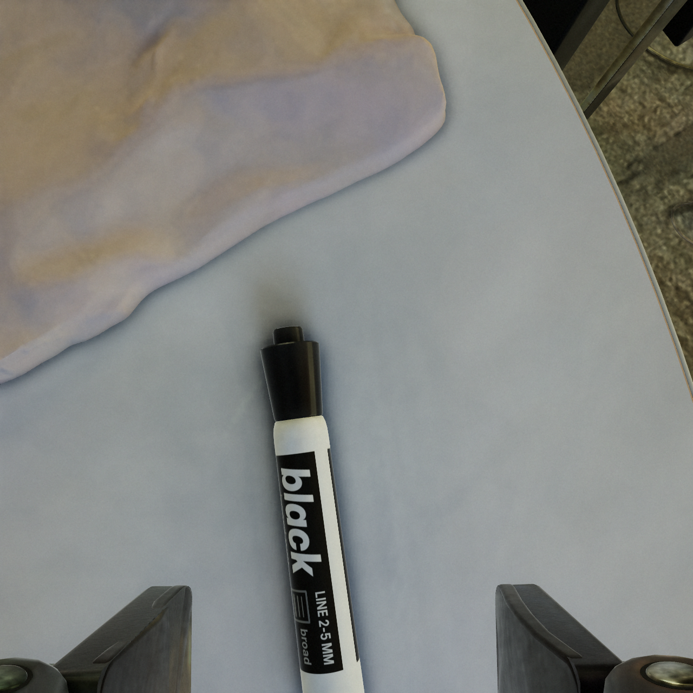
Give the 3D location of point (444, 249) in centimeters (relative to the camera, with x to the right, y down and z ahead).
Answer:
(3.4, -3.3, 22.1)

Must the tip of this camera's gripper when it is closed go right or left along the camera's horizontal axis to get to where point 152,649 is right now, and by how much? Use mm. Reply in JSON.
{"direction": "left", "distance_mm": 24}

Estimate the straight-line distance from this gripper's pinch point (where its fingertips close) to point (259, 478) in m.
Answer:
0.110

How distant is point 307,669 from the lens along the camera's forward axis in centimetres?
18.9

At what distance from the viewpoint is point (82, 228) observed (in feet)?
0.665

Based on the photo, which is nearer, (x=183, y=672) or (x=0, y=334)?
(x=183, y=672)

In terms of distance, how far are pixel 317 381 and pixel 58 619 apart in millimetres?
112

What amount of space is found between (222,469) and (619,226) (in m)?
0.159

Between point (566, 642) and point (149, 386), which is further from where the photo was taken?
point (149, 386)

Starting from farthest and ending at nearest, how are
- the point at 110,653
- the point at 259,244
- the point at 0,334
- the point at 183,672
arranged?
the point at 259,244, the point at 0,334, the point at 183,672, the point at 110,653

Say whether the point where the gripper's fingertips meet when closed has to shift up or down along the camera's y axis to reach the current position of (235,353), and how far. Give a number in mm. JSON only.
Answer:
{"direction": "up", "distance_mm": 46}

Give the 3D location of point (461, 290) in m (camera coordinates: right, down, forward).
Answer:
(0.039, -0.019, 0.219)

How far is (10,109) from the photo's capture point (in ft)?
0.689

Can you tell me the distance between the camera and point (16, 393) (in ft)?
0.696

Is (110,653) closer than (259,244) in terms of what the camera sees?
Yes

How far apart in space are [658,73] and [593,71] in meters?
0.102

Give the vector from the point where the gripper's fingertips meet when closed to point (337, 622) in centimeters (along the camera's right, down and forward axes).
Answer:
(-0.2, 3.3, 8.4)

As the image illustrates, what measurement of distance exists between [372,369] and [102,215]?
100mm

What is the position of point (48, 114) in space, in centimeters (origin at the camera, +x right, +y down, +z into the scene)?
(-9.7, -7.6, 21.0)

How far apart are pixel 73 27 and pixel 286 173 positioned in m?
0.089

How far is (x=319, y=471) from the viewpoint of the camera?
194 millimetres

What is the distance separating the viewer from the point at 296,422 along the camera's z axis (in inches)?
7.69

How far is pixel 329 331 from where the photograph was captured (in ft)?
0.710

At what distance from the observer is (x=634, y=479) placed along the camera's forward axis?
21.3cm

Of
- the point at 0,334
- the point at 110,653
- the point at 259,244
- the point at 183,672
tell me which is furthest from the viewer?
the point at 259,244

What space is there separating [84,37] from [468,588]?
224mm

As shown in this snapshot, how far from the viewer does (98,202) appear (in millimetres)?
202
